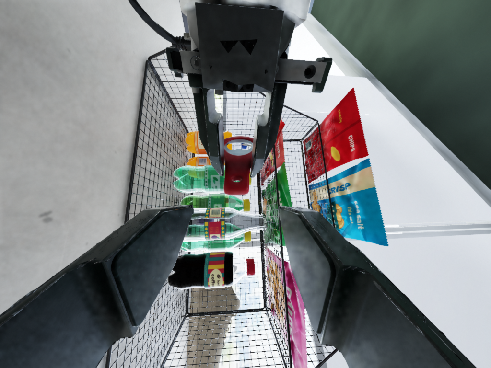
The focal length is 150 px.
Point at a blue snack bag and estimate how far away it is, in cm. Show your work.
Position in the image: (346, 185)
Opposite edges: (347, 169), (363, 240)
Size in pixels = √((363 - 347)² + (240 - 169)²) = 73 px
Physical size ≈ 14.1 cm
Distance = focal length · physical size / size in pixels = 150 · 14.1 / 73 = 29.0 cm
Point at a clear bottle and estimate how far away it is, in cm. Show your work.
Position in the image: (211, 218)
Opposite edges: (222, 207), (223, 239)
Size in pixels = √((223 - 222)² + (239 - 207)²) = 32 px
Physical size ≈ 5.0 cm
Distance = focal length · physical size / size in pixels = 150 · 5.0 / 32 = 23.4 cm
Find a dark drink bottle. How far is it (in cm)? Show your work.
Position in the image: (213, 263)
Opposite edges: (174, 272), (246, 268)
Size in pixels = √((246 - 174)² + (272 - 268)²) = 72 px
Physical size ≈ 13.7 cm
Distance = focal length · physical size / size in pixels = 150 · 13.7 / 72 = 28.5 cm
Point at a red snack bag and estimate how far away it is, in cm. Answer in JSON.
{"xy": [335, 143], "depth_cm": 34.0}
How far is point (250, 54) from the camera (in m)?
0.07
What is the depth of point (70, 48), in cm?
11.9
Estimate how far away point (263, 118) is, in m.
0.12
